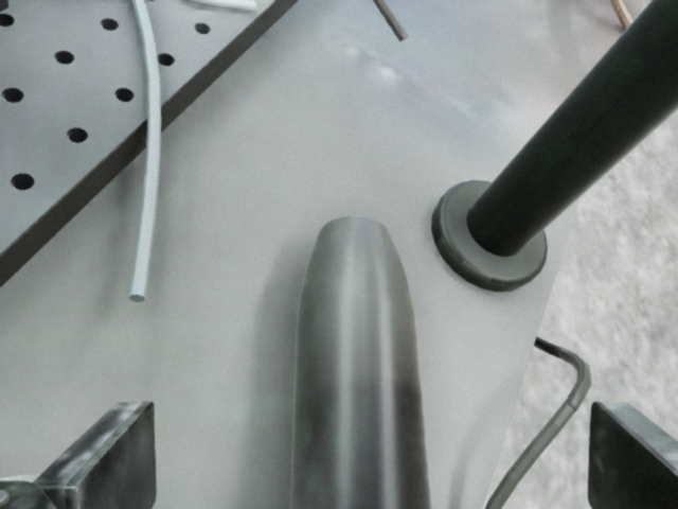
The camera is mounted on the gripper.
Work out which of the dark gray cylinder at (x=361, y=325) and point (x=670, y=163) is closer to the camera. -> The dark gray cylinder at (x=361, y=325), by the look of it.
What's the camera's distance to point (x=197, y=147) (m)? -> It's 0.242 metres away.
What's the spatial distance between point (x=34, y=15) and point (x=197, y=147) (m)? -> Estimated: 0.075 metres.
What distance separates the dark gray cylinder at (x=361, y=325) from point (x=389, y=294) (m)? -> Somewhere around 0.015 metres.
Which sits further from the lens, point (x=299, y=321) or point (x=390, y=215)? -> Farther: point (x=390, y=215)
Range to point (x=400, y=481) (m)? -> Approximately 0.159 metres.
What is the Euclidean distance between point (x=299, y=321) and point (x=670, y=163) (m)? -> My estimate is 1.875 metres.
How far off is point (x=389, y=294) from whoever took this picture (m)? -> 0.189 metres from the camera.
